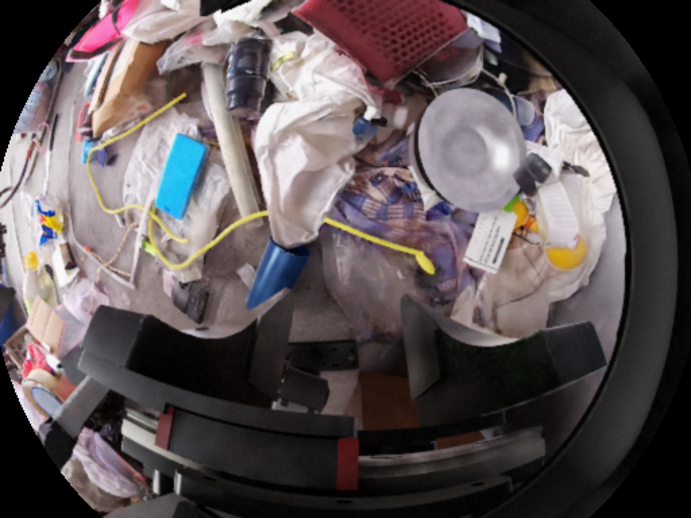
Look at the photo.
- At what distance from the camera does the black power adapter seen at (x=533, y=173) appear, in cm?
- From where the picture was taken, the black power adapter seen at (x=533, y=173) is about 22.1 cm away.
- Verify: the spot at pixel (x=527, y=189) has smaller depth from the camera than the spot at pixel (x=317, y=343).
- yes
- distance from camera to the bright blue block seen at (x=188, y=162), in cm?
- The bright blue block seen at (x=188, y=162) has a depth from the camera of 32.4 cm.
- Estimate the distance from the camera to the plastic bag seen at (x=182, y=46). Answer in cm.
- From where the picture was taken, the plastic bag seen at (x=182, y=46) is about 21.7 cm away.
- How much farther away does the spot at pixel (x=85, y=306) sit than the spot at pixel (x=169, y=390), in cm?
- The distance from the camera to the spot at pixel (x=85, y=306) exceeds that to the spot at pixel (x=169, y=390) by 39.1 cm.
